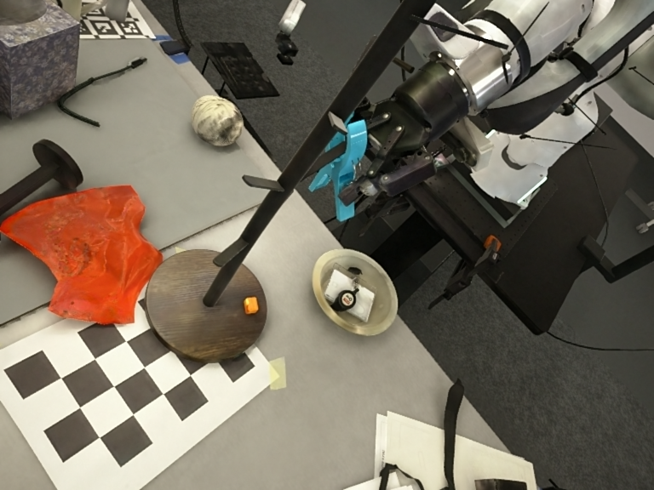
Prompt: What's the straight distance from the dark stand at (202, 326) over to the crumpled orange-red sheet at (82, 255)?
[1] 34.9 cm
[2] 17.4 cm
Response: 2

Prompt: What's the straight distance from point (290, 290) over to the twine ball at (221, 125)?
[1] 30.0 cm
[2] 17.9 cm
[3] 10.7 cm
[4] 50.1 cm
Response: 1

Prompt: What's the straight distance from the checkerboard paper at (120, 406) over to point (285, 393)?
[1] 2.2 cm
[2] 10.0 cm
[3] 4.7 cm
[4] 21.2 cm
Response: 4

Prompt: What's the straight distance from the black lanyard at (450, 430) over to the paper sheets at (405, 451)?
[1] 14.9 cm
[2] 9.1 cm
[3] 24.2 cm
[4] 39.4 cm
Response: 2

